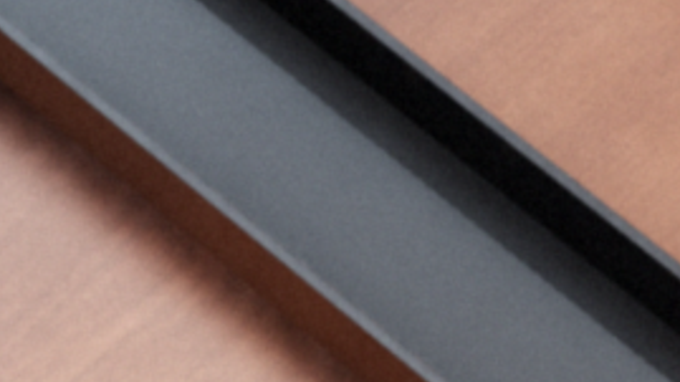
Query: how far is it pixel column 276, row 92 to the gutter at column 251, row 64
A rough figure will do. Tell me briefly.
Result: ~1 cm
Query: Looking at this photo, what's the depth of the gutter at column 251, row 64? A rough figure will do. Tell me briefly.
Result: It's 86 cm away.
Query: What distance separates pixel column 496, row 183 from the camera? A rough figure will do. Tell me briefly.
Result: Looks like 84 cm.
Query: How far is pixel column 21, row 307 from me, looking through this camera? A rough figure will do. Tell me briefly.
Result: Looks like 84 cm.
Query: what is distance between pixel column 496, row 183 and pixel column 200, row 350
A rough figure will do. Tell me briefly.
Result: Around 7 cm.
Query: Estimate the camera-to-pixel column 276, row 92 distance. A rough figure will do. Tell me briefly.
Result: Its depth is about 86 cm.
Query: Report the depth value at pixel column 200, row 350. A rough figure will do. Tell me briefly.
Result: Roughly 83 cm from the viewpoint.
